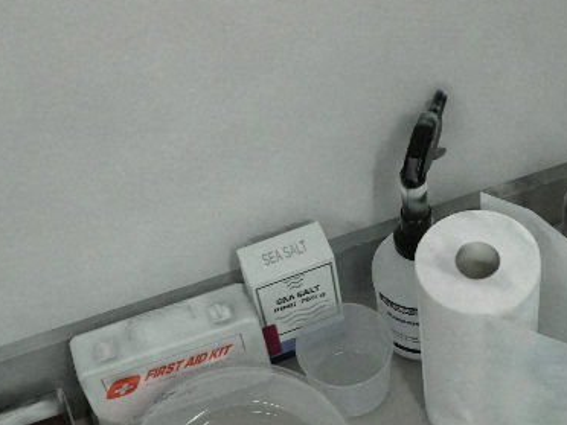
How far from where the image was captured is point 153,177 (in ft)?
4.415

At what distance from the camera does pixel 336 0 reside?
1.232 m

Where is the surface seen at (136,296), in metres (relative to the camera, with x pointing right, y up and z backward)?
(-0.160, -0.091, -1.494)

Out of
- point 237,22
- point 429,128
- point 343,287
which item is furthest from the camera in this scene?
point 343,287

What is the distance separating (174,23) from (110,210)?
9.81 inches

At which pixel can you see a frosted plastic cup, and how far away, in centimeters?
(357, 369), 153.4 centimeters

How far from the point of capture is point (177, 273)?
1484mm

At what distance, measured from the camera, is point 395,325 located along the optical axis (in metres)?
1.487

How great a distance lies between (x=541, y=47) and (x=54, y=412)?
642mm

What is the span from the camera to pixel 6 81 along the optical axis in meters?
1.186

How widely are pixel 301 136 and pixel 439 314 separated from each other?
23.4 cm

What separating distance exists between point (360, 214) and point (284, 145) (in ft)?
0.554

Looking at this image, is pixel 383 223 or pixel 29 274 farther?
pixel 383 223

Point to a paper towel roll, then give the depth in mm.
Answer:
(493, 309), 1235 mm

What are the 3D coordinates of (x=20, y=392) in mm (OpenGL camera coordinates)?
(-297, -203, -1539)

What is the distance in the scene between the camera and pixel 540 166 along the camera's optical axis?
153.1 cm

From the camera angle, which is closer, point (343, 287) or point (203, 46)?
point (203, 46)

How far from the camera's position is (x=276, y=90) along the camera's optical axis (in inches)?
51.24

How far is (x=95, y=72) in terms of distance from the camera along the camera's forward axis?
121.0 centimetres
